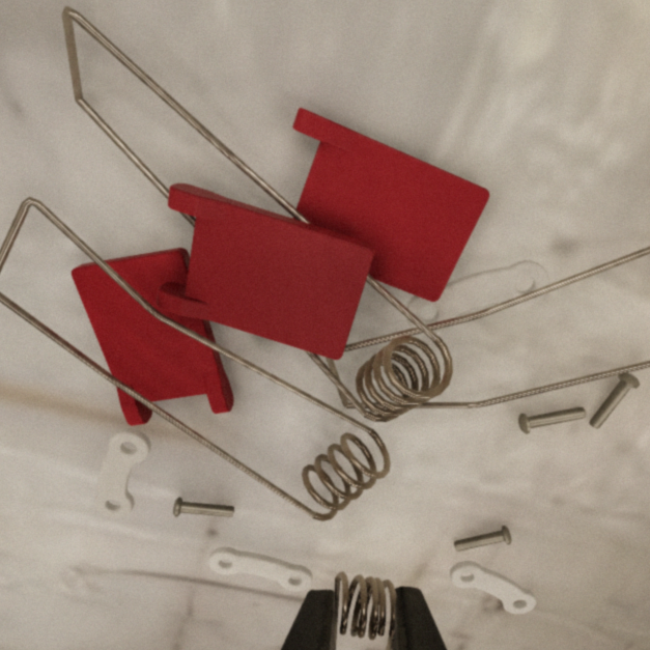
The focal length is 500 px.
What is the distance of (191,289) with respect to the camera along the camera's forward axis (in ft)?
0.230

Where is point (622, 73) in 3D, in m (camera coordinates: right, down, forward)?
(0.038, -0.032, 0.062)

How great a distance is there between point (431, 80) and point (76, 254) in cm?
5.6

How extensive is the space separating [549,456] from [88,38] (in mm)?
95

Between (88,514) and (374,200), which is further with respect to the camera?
(88,514)

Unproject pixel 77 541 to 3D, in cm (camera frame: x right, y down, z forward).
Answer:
(-5.0, 4.4, 10.3)

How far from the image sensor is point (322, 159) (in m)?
0.065

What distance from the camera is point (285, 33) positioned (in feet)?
0.205

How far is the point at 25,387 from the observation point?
8.7 centimetres

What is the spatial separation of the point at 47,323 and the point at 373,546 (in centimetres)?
7.2

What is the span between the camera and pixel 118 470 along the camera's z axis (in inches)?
3.58

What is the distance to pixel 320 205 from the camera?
0.220 ft

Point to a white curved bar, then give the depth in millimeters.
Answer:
(486, 584), 101 millimeters

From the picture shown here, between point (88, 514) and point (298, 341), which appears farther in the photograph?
point (88, 514)

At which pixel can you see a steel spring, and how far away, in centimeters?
[362,598], 8.4 centimeters

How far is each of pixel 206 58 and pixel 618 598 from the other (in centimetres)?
12.7

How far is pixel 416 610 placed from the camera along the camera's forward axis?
82 mm

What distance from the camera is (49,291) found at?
0.079m

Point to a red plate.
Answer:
[352,184]
